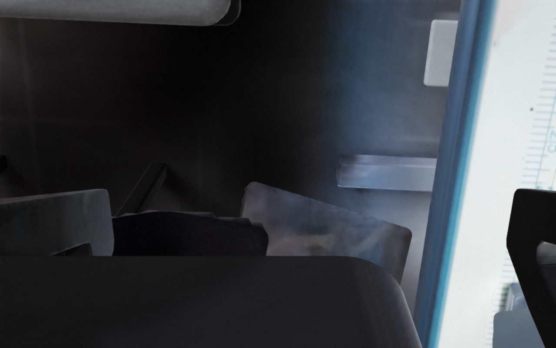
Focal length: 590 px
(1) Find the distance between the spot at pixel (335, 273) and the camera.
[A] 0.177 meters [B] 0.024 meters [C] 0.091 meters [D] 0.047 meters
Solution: D
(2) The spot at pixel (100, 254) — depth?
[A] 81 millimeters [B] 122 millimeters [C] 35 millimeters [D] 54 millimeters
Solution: B
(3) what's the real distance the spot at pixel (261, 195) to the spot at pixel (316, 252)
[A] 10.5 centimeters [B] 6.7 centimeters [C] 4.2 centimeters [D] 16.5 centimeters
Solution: A
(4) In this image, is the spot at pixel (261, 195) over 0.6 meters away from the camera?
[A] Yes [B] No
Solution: A
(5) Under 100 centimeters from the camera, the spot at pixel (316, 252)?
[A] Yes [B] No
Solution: A
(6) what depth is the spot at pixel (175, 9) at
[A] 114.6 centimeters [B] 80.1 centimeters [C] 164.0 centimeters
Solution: B
